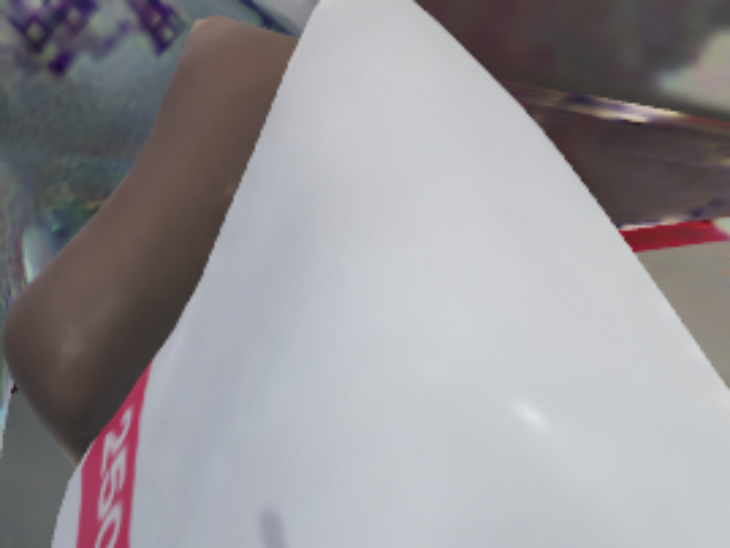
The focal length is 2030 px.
depth at the spot at pixel (481, 337): 14.6 centimeters
the spot at pixel (563, 348) observed depth: 14.7 centimeters
the spot at pixel (639, 427) distance to camera: 14.7 centimeters
the spot at pixel (563, 348) / the spot at pixel (443, 329) distance: 0.9 centimeters
distance from camera to the spot at pixel (308, 302): 15.3 centimeters
